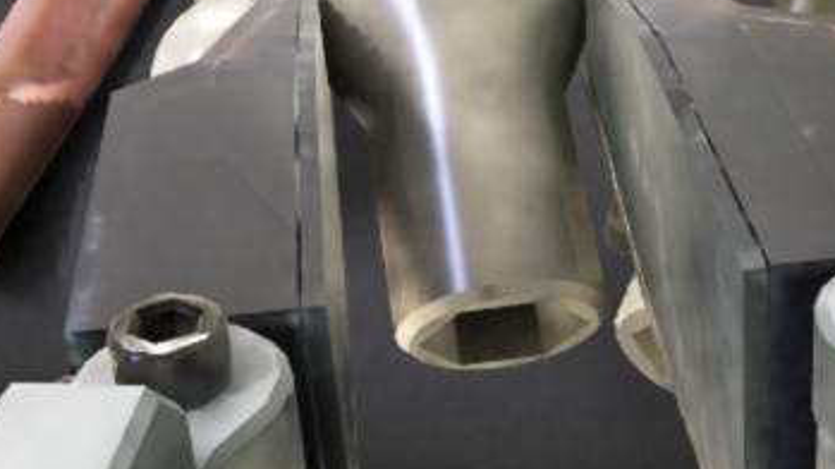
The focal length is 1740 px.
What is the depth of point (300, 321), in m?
0.08
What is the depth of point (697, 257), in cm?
9.3
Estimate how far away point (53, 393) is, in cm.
6.3
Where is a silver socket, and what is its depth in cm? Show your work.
Location: (474, 192)
Edge pixels: (339, 98), (583, 44)
Size in pixels = sqrt((583 - 339)^2 + (98 - 44)^2) = 250 px
Real size: about 1.8 cm
Depth = focal length * real size / size in pixels = 1740 * 1.8 / 250 = 12.5 cm
